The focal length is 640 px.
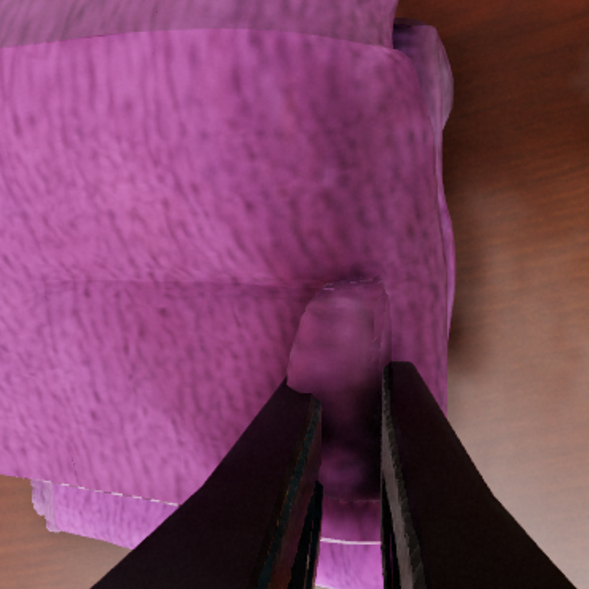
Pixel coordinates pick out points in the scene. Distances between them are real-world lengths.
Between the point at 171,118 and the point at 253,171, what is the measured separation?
0.014 m

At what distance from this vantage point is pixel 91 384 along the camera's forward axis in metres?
0.121

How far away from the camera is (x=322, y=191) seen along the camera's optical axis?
0.092 m

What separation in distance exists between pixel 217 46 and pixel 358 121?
2.3 cm

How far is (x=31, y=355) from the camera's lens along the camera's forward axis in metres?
0.124

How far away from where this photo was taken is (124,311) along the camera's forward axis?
4.52 inches

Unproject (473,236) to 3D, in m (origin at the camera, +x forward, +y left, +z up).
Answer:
(0.157, -0.045, 0.015)

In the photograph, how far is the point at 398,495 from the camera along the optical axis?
6.4 centimetres

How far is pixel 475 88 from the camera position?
0.492ft

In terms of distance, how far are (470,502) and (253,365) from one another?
0.051 meters

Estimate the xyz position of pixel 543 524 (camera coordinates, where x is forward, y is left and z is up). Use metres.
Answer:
(0.164, -0.062, -0.055)

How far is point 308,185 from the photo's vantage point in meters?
0.092

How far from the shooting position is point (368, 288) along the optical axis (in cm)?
9.2

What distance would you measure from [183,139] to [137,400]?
0.159 ft

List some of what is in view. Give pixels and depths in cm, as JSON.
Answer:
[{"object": "purple cloth", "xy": [193, 230], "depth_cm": 10.1}]
